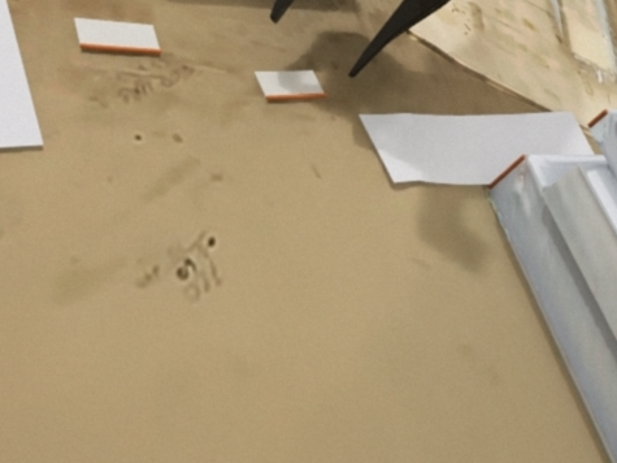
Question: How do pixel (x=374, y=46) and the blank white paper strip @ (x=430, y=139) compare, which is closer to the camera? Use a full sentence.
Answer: Between the blank white paper strip @ (x=430, y=139) and pixel (x=374, y=46), the nearer to the camera turns out to be pixel (x=374, y=46).

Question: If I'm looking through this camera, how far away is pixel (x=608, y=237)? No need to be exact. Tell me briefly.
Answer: The z-distance from the camera to pixel (x=608, y=237) is 34 cm.

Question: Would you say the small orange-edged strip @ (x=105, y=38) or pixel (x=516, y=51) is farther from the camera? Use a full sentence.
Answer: Depth comparison of the small orange-edged strip @ (x=105, y=38) and pixel (x=516, y=51): the farther is pixel (x=516, y=51).

